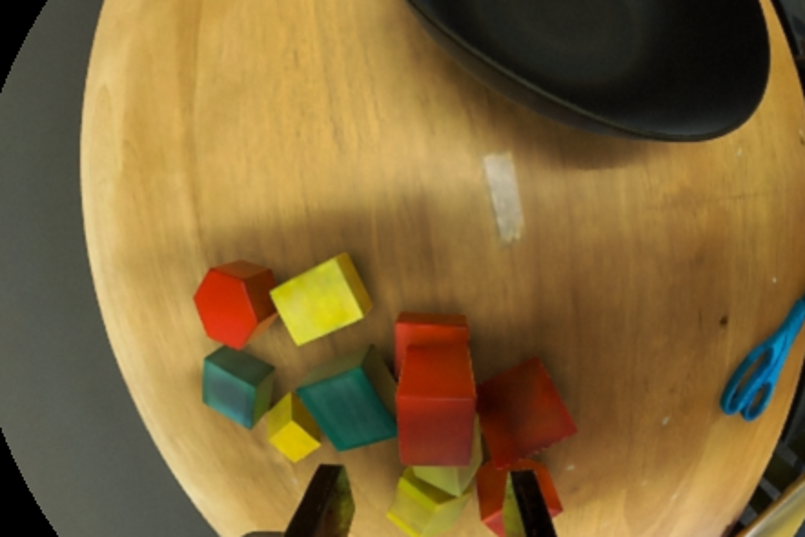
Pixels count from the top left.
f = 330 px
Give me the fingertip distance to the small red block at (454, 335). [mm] 70
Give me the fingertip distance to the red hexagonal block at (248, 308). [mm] 103
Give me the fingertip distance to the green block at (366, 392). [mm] 61
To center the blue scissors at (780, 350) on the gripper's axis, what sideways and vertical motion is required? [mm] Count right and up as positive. 268, -18
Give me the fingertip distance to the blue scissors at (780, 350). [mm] 279
